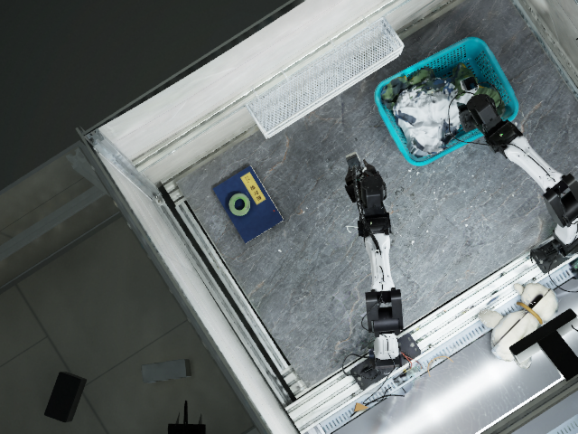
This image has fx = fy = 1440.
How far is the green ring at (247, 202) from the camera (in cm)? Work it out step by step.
Actual size ~ 6.3 cm
Edges: (231, 212), (247, 196)
Size in the image = sqrt((247 - 231)**2 + (212 - 196)**2) = 23 px
Depth = focal length * actual size / size in the image = 1440 * 6.3 / 23 = 394.4 cm
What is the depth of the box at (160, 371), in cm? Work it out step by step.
Actual size ~ 14.4 cm
Edges: (141, 374), (190, 367)
Size in the image = sqrt((190 - 141)**2 + (374 - 367)**2) = 49 px
Depth = focal length * actual size / size in the image = 1440 * 14.4 / 49 = 423.2 cm
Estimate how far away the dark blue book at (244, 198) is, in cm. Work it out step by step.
Actual size ~ 18.5 cm
Edges: (231, 177), (265, 232)
Size in the image = sqrt((265 - 231)**2 + (232 - 177)**2) = 65 px
Depth = focal length * actual size / size in the image = 1440 * 18.5 / 65 = 409.8 cm
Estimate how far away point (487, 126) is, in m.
3.824
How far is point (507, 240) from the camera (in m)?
4.116
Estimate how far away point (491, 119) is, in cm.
382.0
